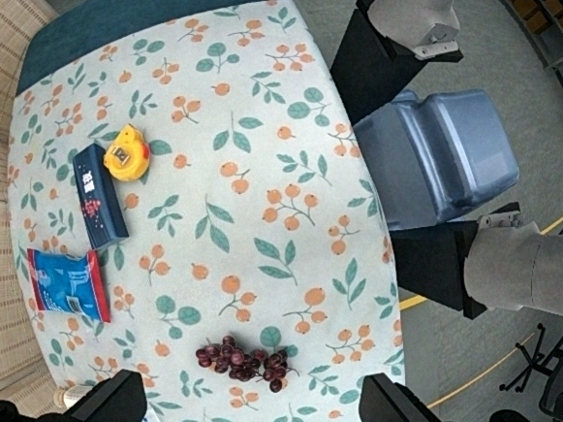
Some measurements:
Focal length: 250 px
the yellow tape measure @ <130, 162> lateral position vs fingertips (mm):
left by 189
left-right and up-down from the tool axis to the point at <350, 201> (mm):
right by 135; up by 111
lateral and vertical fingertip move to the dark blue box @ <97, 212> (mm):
left by 237; up by 91
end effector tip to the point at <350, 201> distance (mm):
321
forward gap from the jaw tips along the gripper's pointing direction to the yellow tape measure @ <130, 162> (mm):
238
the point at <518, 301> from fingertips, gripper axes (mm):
right by 384; down by 46; forward by 140
